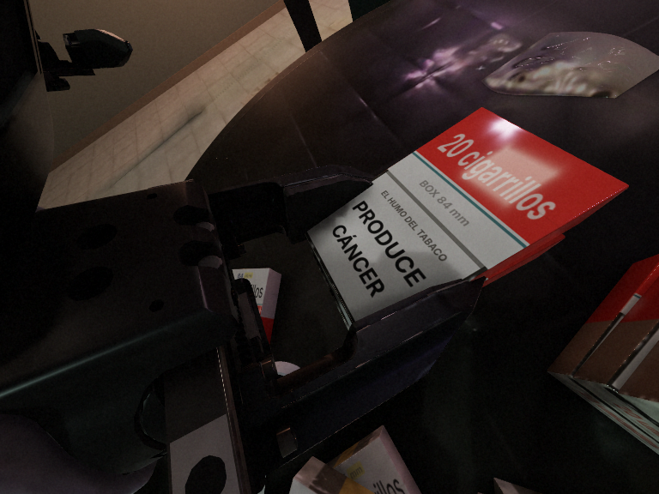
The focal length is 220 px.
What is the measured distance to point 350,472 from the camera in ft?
0.418

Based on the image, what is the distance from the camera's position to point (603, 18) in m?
0.219

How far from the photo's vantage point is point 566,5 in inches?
9.49

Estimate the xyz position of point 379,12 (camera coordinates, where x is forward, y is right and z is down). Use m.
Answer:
(0.366, 0.085, -0.397)

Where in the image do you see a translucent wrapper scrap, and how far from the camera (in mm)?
[532,73], 208 mm

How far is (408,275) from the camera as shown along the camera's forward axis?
0.239ft

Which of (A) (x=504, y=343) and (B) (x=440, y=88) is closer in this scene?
(A) (x=504, y=343)

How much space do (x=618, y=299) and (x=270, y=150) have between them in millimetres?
359

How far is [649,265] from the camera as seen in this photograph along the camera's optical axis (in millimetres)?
124

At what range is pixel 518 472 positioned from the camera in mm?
122

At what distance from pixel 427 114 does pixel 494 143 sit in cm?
20.4

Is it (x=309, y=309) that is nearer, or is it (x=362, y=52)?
(x=309, y=309)

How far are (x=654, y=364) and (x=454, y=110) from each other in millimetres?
246

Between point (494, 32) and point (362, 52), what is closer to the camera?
point (494, 32)

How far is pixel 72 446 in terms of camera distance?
33 millimetres

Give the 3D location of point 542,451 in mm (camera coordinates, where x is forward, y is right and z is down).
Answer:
(122, 120, 115)

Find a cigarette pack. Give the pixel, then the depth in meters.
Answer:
(486, 159), 0.080 meters

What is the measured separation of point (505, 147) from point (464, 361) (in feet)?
0.451

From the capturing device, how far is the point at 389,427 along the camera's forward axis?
0.485 feet
